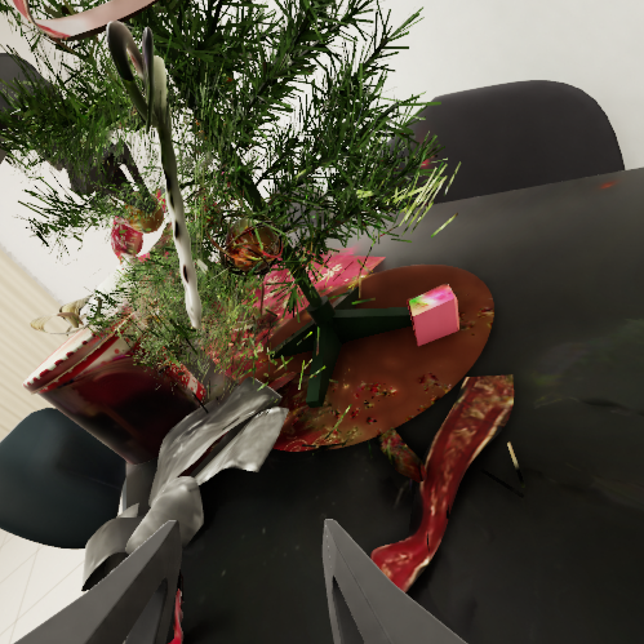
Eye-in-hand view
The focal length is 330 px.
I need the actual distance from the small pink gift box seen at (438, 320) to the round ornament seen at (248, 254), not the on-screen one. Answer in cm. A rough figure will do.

around 19 cm

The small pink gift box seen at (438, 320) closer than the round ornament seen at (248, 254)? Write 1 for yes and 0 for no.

0

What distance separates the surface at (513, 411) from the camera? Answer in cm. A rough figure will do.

around 23 cm

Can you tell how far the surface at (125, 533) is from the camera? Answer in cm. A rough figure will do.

around 24 cm

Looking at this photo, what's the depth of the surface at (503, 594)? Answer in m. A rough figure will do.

around 0.15 m

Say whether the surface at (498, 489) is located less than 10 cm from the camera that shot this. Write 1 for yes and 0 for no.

0

